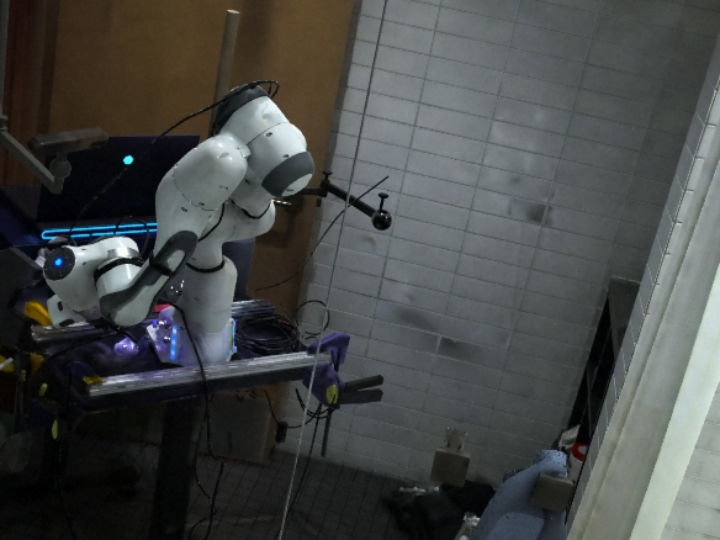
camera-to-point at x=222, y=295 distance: 2.26 metres
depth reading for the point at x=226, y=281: 2.25 metres
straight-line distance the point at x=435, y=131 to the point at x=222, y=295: 1.28 metres
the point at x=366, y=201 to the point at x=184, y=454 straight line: 1.27 metres
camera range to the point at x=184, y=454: 2.42 metres
